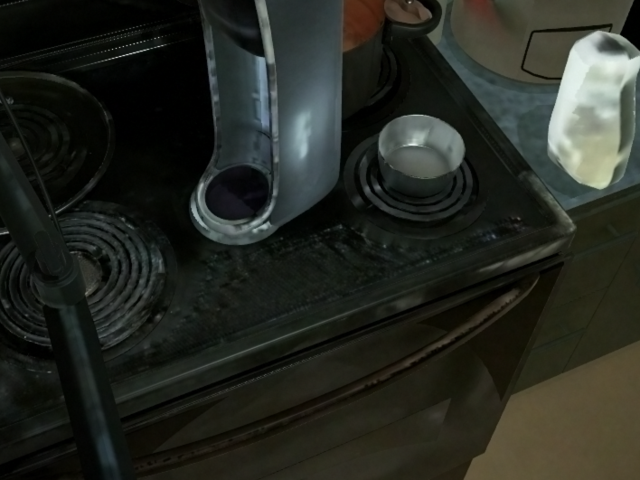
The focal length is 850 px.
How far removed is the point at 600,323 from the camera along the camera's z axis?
1723 millimetres

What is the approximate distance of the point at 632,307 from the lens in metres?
1.734

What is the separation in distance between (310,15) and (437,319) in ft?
1.384

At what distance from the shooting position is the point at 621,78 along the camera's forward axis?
102.5 cm

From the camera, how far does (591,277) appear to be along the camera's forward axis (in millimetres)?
1517

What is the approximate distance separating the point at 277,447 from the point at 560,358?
0.852 m

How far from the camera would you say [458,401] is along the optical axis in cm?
131.7

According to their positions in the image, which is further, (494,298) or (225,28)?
(494,298)

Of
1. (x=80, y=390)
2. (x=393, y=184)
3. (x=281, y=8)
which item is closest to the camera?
(x=80, y=390)

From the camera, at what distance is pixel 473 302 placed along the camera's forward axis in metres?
1.063

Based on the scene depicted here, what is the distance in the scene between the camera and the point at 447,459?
151.8cm

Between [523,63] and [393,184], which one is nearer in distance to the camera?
[393,184]

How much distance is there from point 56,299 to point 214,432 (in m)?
0.492

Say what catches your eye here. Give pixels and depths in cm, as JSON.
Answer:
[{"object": "grey soda maker", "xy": [298, 37], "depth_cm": 83.9}, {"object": "steel bowl", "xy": [436, 159], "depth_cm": 110.8}, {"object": "white container", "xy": [582, 152], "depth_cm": 107.8}]

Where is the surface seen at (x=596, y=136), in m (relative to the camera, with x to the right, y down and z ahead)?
(0.347, -0.131, 1.061)

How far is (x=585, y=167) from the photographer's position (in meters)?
1.092

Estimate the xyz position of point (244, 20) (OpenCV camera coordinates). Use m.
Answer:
(-0.072, -0.210, 0.810)

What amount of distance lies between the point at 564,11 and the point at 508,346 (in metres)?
0.477
